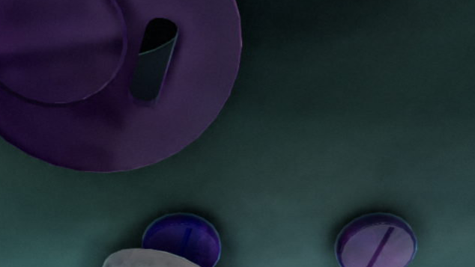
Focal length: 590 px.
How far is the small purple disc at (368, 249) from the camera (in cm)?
9.6
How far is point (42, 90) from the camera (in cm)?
5.6
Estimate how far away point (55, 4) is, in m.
0.052
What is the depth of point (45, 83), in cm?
5.6
